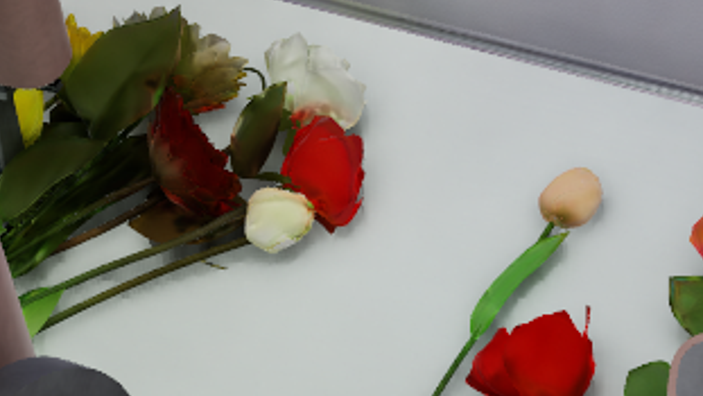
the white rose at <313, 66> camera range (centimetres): 206
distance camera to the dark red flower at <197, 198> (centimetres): 201
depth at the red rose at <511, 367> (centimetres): 185
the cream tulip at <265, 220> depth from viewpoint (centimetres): 198
